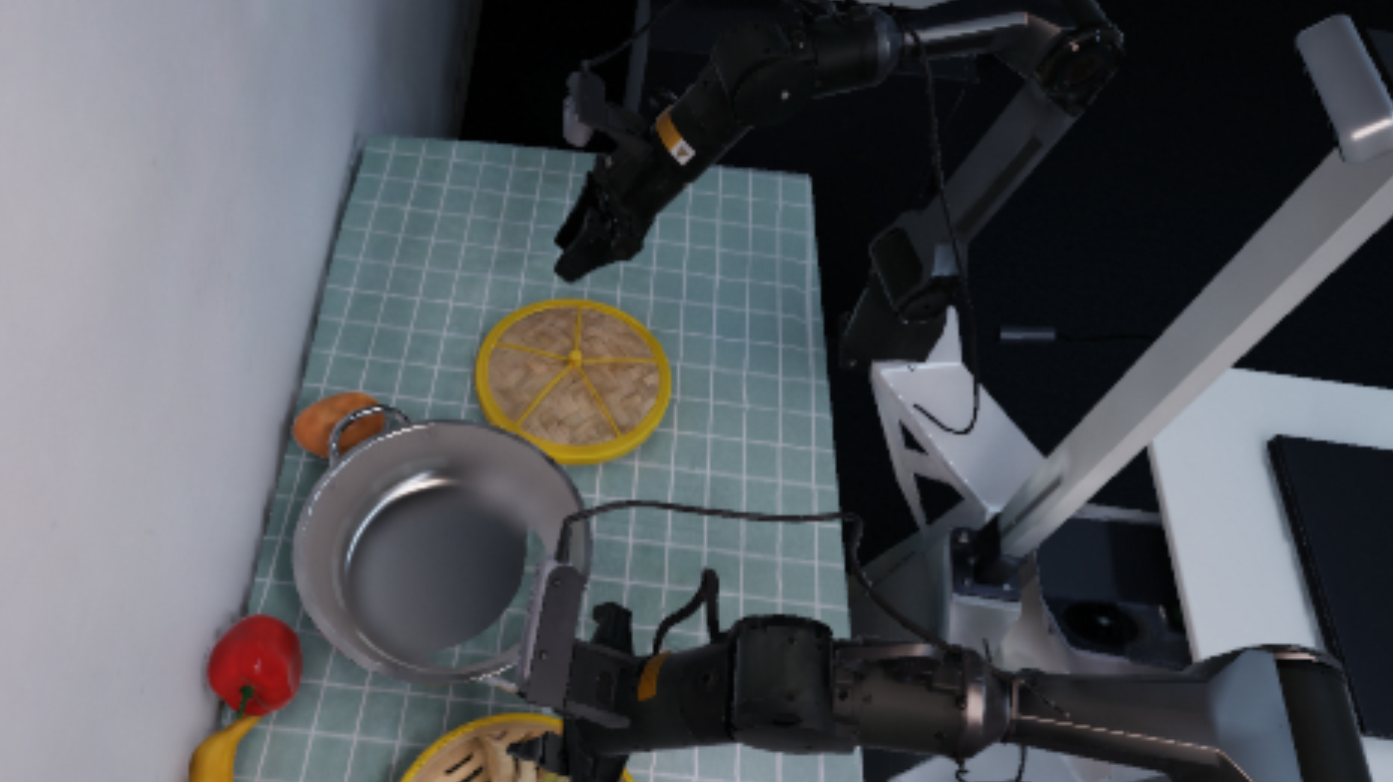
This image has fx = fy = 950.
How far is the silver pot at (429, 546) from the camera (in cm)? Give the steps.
Actual size ~ 22.4 cm
Edge pixels: (306, 500), (521, 581)
Size in the image = sqrt((521 - 306)**2 + (581 - 500)**2) = 230 px
Depth = focal length * actual size / size in the image = 950 * 22.4 / 230 = 92.5 cm
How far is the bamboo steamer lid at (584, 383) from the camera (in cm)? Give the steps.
Actual size ~ 22.1 cm
Edge pixels: (491, 331), (658, 425)
Size in the image = sqrt((658 - 491)**2 + (425 - 331)**2) = 192 px
Depth = focal length * actual size / size in the image = 950 * 22.1 / 192 = 109.3 cm
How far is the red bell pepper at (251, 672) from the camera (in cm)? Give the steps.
Actual size ~ 8.4 cm
Edge pixels: (225, 699), (293, 630)
Size in the image = sqrt((293 - 225)**2 + (699 - 630)**2) = 97 px
Depth = focal length * actual size / size in the image = 950 * 8.4 / 97 = 82.3 cm
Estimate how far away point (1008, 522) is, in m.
0.913
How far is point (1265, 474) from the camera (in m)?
1.001
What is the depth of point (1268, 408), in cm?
104.5
